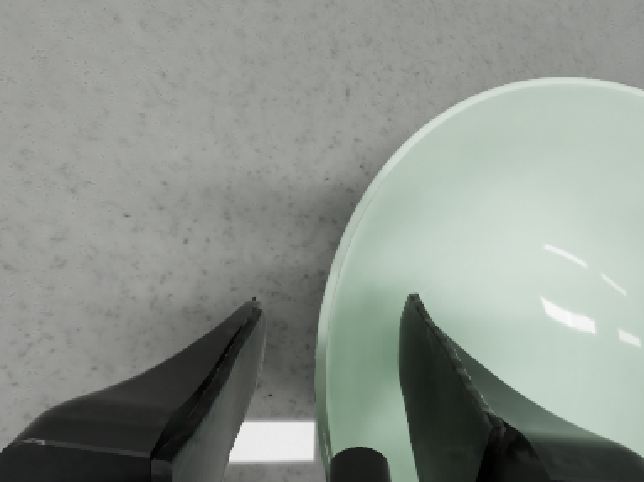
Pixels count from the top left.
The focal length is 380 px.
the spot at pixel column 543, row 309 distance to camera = 19.7 cm
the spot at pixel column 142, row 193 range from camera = 19.1 cm
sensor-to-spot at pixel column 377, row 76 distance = 22.6 cm
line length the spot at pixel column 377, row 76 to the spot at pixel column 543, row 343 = 17.6 cm
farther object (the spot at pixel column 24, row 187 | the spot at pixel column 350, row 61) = The spot at pixel column 350, row 61
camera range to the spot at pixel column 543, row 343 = 19.5 cm
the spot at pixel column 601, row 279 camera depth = 18.7 cm
